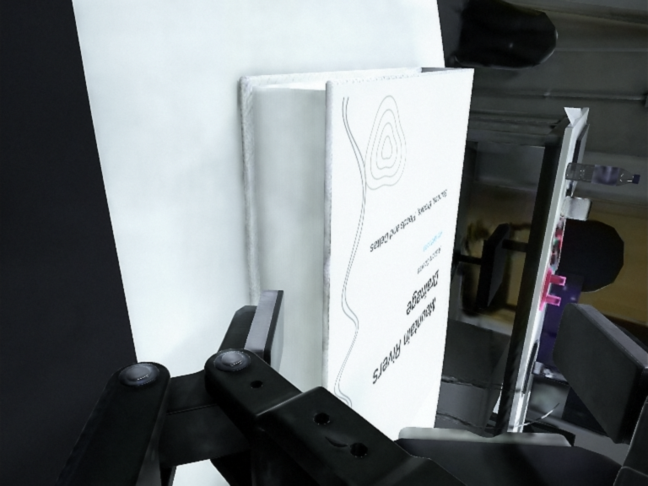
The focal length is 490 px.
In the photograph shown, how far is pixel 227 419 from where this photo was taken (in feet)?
0.34

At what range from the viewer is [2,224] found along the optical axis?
4.50 inches

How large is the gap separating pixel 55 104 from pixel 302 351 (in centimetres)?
13.4

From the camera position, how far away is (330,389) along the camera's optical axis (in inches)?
8.16

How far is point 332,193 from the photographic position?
17.4cm

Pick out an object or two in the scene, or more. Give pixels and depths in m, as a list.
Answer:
- water bottle (618, 173): 1.651 m

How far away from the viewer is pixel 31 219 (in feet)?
0.39

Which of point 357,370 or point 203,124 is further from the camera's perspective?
point 357,370

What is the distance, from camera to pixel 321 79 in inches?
8.61

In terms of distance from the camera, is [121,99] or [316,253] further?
[316,253]

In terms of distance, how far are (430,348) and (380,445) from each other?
0.935 ft

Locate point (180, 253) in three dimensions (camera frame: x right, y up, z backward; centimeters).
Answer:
(-5.0, -0.4, -16.9)

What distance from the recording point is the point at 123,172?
143mm

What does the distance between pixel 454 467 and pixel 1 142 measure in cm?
11.7

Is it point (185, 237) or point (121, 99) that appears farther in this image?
point (185, 237)

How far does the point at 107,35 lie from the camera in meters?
0.13

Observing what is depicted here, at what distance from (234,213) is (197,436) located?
0.10 meters

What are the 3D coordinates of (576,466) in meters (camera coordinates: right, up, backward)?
(0.043, -0.038, -0.083)
